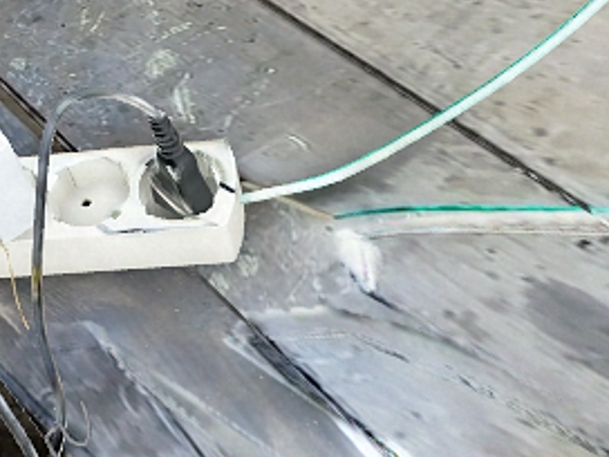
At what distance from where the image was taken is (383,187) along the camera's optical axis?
0.456 metres

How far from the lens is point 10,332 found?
426mm

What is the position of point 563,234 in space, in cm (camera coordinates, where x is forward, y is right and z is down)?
(43.3, 10.6, 0.1)

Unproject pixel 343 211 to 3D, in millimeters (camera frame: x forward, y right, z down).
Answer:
(450, 16, -8)

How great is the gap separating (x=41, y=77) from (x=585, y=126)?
277 mm

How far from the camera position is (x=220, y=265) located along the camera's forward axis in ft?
1.439

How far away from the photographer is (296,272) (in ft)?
1.422

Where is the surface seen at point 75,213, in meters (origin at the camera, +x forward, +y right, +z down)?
(0.446, -0.107, -0.006)

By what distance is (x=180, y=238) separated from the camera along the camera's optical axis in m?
0.421

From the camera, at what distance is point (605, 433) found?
15.11 inches

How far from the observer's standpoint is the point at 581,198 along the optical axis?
0.443m

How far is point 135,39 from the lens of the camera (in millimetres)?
529

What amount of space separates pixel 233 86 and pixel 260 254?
10.6 centimetres

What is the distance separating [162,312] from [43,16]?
22.0 cm

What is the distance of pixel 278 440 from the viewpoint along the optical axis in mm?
390
